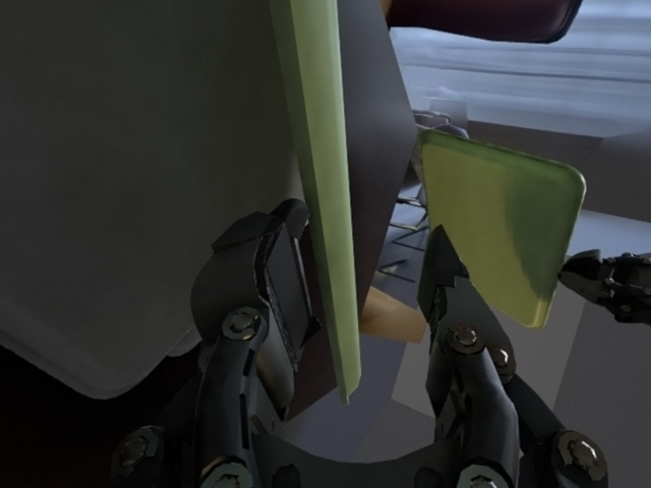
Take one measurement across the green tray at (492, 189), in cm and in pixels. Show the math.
True size ≈ 20.3 cm
Edge pixels: (427, 209), (567, 251)
Apparent size = √((567 − 427)² + (251 − 209)²) = 146 px
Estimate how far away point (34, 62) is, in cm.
12.0
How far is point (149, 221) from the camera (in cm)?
17.7
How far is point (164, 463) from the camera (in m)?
0.067
